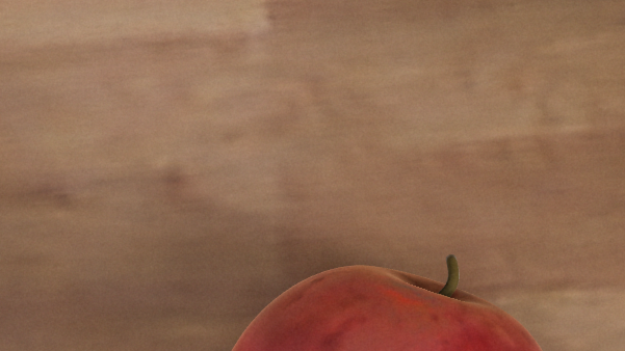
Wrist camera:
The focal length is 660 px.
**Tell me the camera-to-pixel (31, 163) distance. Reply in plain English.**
Approximately 0.229 m.

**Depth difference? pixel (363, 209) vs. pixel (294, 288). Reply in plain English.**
0.066 m.

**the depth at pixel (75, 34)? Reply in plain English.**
0.247 m, roughly.

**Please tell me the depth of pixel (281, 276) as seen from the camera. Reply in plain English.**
Close to 0.204 m.

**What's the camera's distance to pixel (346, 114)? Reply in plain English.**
Somewhere near 0.223 m.

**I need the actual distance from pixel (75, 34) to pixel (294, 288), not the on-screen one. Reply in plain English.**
0.148 m or so.

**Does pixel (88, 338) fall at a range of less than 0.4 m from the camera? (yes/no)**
yes

